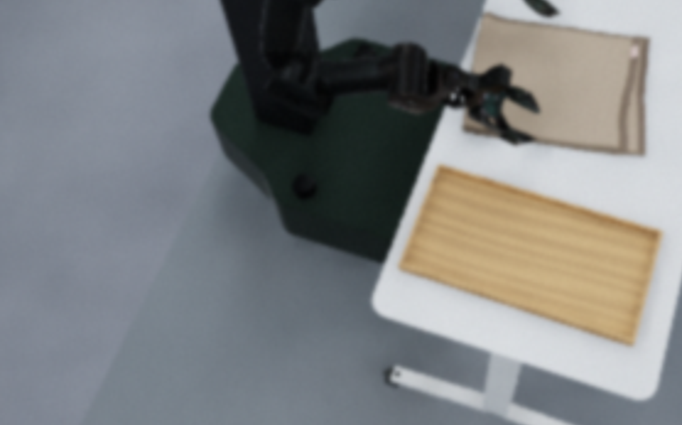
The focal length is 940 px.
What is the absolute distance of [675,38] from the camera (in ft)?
7.25

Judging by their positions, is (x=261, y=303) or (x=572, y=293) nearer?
(x=572, y=293)

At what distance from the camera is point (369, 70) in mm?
1914

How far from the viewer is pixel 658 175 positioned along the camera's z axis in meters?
2.05

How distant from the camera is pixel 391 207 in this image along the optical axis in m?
2.60

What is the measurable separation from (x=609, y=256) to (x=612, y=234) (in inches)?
2.05

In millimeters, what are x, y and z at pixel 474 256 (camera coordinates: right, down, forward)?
(284, 93, 1998)

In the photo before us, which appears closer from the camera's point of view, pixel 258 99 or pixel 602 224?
pixel 602 224

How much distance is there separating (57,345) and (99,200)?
0.48m

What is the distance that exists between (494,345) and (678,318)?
105.2 cm

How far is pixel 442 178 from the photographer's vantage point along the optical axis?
208.8cm

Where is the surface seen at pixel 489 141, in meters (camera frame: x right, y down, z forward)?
(0.337, -0.162, 2.128)

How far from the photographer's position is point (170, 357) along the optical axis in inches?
109.90

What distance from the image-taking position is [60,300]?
2.90 meters

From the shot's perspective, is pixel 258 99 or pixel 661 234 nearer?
pixel 661 234

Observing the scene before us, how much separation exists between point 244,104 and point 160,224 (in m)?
0.49

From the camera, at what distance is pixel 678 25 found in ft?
7.30
